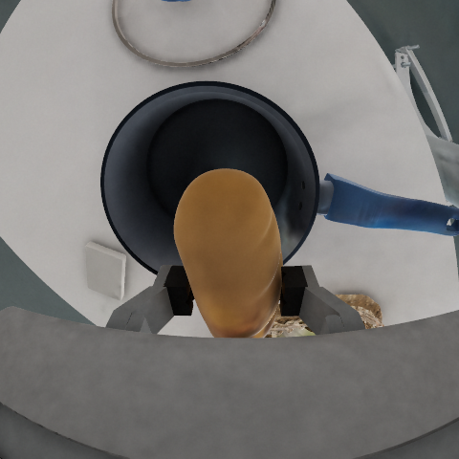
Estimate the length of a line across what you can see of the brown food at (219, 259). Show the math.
Physical size ≈ 4.0 cm
Endpoints: (185, 271), (280, 239)
Apparent size = √((280 - 185)² + (271 - 239)²) = 100 px
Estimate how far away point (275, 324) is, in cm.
32.1
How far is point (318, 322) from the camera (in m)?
0.092
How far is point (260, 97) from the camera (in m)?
0.144
